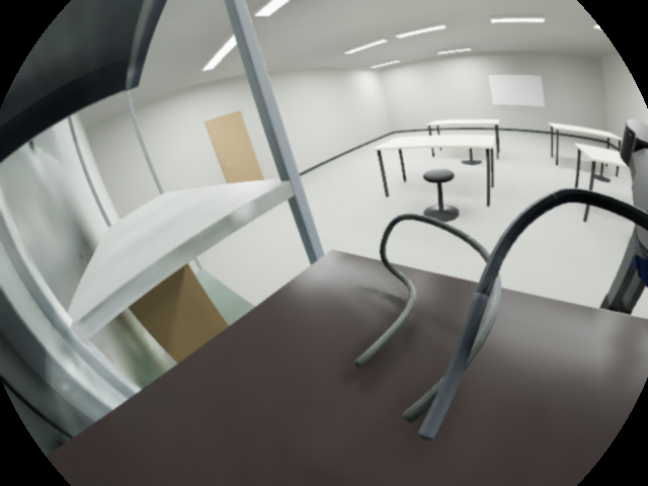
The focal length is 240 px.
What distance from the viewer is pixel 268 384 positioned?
0.359 feet

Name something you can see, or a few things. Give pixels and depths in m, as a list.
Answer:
- grey cable (375, 346): 0.108 m
- dark blue-grey cable (431, 424): 0.042 m

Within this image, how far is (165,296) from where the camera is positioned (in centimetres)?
57.8

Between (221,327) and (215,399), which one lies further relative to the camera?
(221,327)

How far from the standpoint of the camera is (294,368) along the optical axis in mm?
117

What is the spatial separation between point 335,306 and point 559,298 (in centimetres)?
200.1

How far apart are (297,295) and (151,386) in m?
0.127

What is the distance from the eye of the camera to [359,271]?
0.604 feet

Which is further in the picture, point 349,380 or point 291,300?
point 291,300

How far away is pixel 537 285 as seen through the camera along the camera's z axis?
1.322 meters

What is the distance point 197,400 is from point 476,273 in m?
2.040

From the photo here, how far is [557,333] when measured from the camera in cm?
8.1

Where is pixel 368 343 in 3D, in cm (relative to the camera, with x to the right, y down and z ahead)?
(2.4, 5.5, 12.2)

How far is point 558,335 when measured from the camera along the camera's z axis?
8.0 cm

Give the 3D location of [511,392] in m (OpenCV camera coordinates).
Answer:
(0.084, 0.066, 0.070)

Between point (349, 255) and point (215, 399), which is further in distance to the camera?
point (349, 255)

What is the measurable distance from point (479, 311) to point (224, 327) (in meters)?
0.826

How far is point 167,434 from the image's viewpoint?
8.0 centimetres
